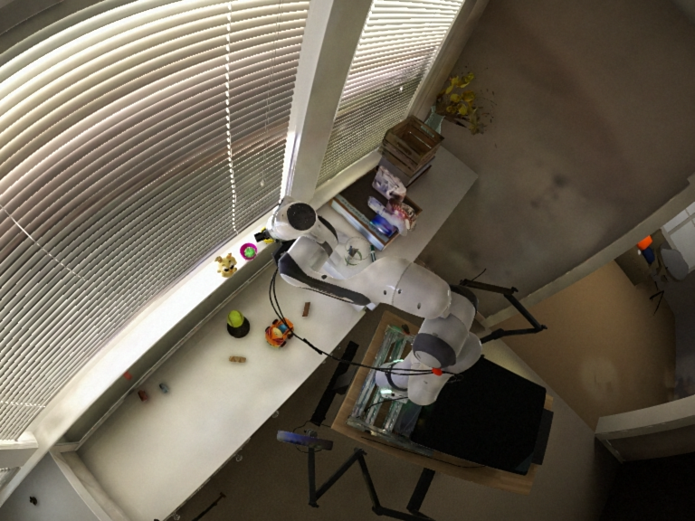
Q: Which would the camera see as farther away: the wooden crate located at (x=398, y=135) or the orange toy car located at (x=280, y=332)?
A: Of the wooden crate located at (x=398, y=135) and the orange toy car located at (x=280, y=332), the more remote from the camera is the wooden crate.
Q: Work out how far the shallow box located at (x=347, y=199) is from the camera's viewpoint. Answer in centimetres.
A: The z-distance from the camera to the shallow box located at (x=347, y=199) is 124 cm.
Q: How much depth separates the vase located at (x=435, y=120) from point (x=318, y=416)? Answer in centimetres.
A: The distance from the camera to point (x=318, y=416) minus the distance to the vase located at (x=435, y=120) comes out to 24 cm.
Q: closer to camera: the clear plastic cup located at (x=352, y=261) or the cream toy rabbit located at (x=225, y=271)?
A: Of the two, the clear plastic cup located at (x=352, y=261) and the cream toy rabbit located at (x=225, y=271), the one nearest the camera is the cream toy rabbit.
Q: Please tell me the depth of point (x=471, y=299) as seen from the camera. Answer in centimetres.
A: The distance between the lens and point (x=471, y=299) is 68 cm.
Q: Compared with point (x=378, y=245), is point (x=140, y=223) farther from the camera?
A: No.
Q: What's the camera depth reading for point (x=584, y=265)? Answer in centimetres.
A: The distance from the camera to point (x=584, y=265) is 146 cm.
